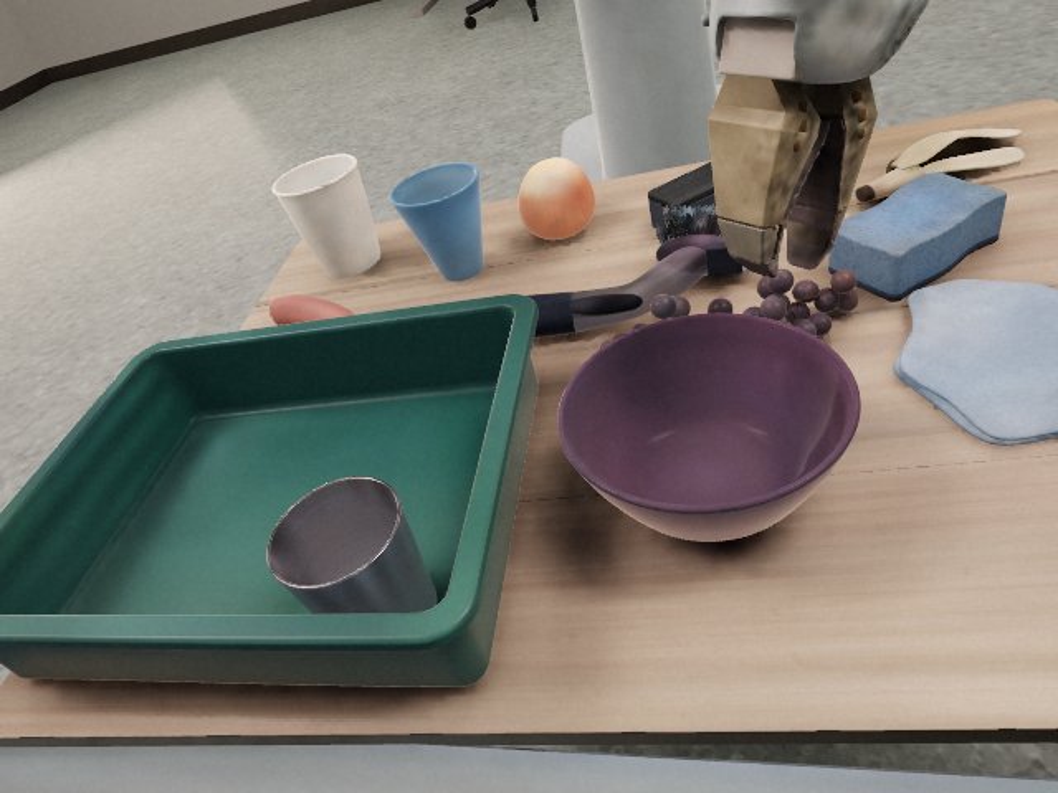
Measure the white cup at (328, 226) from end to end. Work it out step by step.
Real size: about 12.3 cm
Opposite edges: (310, 161), (342, 277)
Size in the image = sqrt((342 - 310)^2 + (277 - 161)^2) = 120 px
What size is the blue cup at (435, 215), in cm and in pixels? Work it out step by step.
Real size: about 10.2 cm
Opposite edges: (433, 165), (439, 274)
Size in the image = sqrt((439 - 433)^2 + (274 - 165)^2) = 109 px
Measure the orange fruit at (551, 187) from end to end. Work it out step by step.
Real size: about 7.8 cm
Opposite edges: (542, 160), (568, 237)
Size in the image = sqrt((568 - 542)^2 + (237 - 160)^2) = 81 px
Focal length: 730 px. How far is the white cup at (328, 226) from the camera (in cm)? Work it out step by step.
Distance = focal length * real size / size in the image = 730 * 12.3 / 120 = 74.8 cm
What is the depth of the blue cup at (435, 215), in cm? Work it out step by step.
Distance = focal length * real size / size in the image = 730 * 10.2 / 109 = 68.3 cm
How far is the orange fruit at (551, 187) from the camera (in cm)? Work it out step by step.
Distance = focal length * real size / size in the image = 730 * 7.8 / 81 = 70.3 cm
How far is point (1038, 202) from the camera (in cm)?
56.8
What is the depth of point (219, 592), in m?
0.458
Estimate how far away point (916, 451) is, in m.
0.416
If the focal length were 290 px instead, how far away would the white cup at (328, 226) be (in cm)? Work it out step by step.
Distance = focal length * real size / size in the image = 290 * 12.3 / 120 = 29.7 cm
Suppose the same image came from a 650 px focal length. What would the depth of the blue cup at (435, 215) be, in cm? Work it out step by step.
Distance = focal length * real size / size in the image = 650 * 10.2 / 109 = 60.8 cm
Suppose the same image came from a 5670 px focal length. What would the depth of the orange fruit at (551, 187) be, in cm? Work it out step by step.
Distance = focal length * real size / size in the image = 5670 * 7.8 / 81 = 546.0 cm
